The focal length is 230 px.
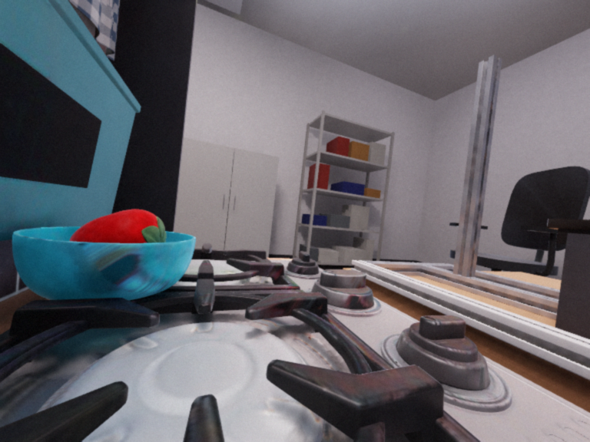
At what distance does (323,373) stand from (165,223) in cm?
27.0

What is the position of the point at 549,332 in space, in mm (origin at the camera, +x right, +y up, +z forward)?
(175, -77, 155)

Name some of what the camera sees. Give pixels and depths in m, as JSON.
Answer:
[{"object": "blue bowl", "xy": [34, 260], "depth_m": 0.086}, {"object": "knob", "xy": [448, 350], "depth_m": 0.092}]

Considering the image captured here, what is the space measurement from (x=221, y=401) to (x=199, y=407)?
0.020 metres

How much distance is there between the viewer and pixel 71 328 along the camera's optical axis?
0.080 metres

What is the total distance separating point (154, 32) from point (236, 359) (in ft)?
1.143

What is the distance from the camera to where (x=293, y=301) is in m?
0.116

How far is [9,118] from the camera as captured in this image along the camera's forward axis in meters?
0.090

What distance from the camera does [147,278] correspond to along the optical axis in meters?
0.102

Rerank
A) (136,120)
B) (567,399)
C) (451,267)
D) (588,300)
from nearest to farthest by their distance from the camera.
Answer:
1. (567,399)
2. (588,300)
3. (136,120)
4. (451,267)

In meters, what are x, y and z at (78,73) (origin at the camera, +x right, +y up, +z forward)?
(-0.120, 0.082, 0.125)

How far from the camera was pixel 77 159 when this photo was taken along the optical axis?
140mm

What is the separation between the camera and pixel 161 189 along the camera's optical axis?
0.270m

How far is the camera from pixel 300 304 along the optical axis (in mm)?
118

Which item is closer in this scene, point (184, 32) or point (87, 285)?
point (87, 285)

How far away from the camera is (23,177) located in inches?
4.05

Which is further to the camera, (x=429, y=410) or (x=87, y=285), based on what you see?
(x=87, y=285)

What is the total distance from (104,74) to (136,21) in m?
0.169
